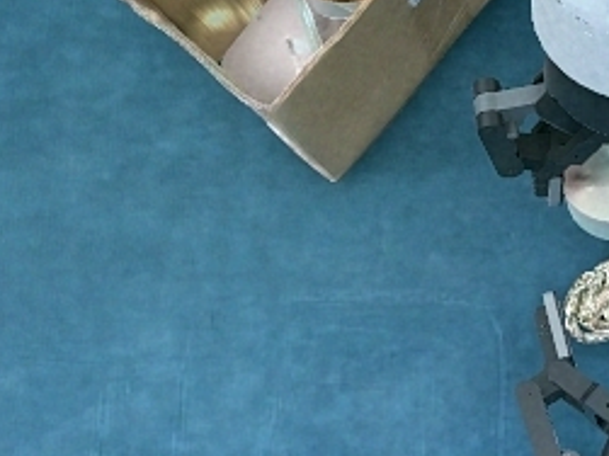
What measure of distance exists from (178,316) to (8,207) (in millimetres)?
156

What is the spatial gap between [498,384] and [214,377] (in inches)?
7.21

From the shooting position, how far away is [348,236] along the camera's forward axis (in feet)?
2.844

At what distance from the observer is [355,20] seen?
0.728 meters

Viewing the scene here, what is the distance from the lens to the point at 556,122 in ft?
1.954

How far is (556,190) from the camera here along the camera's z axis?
664 mm

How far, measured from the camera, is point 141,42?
3.077 feet

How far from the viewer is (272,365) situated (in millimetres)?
859

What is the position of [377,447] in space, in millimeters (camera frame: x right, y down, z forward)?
(45, 137, 831)

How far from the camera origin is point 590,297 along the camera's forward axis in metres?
0.775

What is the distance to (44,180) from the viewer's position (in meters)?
0.932

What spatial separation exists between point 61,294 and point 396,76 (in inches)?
10.89

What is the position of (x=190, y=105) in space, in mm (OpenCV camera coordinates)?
(-80, -86, 917)

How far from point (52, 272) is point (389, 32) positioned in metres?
0.300

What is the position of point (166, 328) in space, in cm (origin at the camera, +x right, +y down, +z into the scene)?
(-9.3, 6.8, 88.3)

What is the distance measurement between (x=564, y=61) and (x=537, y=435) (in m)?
0.221

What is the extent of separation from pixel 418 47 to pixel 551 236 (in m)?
0.144

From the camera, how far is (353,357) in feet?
2.781
